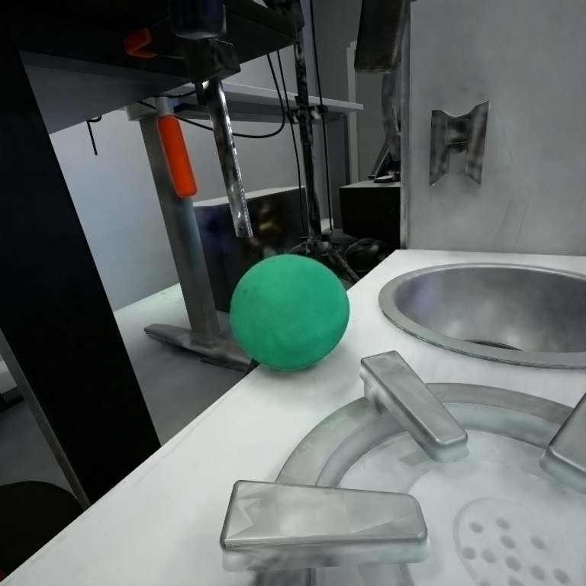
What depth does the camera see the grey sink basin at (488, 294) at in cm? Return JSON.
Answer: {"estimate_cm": 29.3}
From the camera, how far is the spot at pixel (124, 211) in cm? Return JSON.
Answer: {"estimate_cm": 156.6}
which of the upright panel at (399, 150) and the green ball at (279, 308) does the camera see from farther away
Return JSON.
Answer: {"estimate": "upright panel"}
